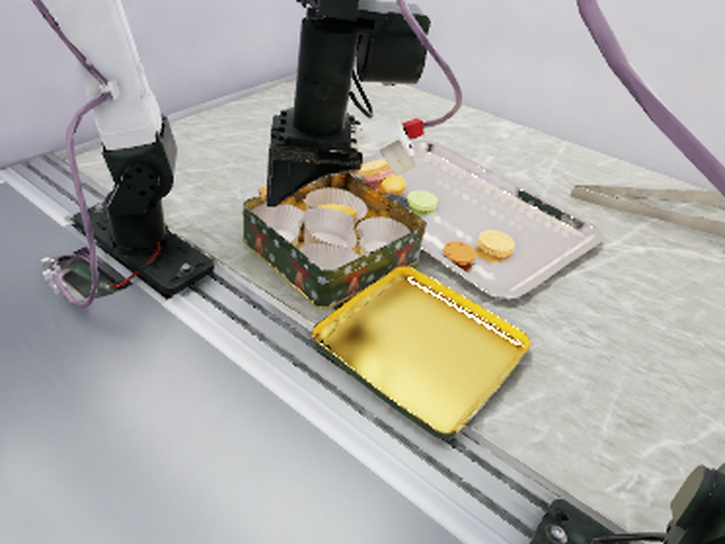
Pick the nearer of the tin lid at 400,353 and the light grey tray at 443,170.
The tin lid, I think.
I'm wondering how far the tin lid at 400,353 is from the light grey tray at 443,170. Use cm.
Looks like 42.3cm.
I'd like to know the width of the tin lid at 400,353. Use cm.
18.0cm
